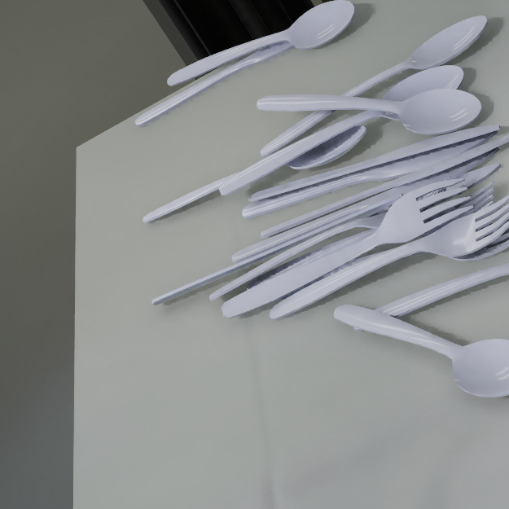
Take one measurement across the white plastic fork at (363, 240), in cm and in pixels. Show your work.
Real size ≈ 14.5 cm
Edges: (223, 314), (466, 187)
Size in the image = √((466 - 223)² + (314 - 187)²) = 274 px
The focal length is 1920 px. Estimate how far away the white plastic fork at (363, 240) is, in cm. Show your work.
Distance = focal length · real size / size in the image = 1920 · 14.5 / 274 = 101.6 cm
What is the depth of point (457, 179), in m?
0.945
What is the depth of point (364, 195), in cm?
101.2
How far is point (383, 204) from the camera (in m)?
0.979
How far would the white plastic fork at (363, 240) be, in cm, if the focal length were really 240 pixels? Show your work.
Distance = focal length · real size / size in the image = 240 · 14.5 / 274 = 12.7 cm
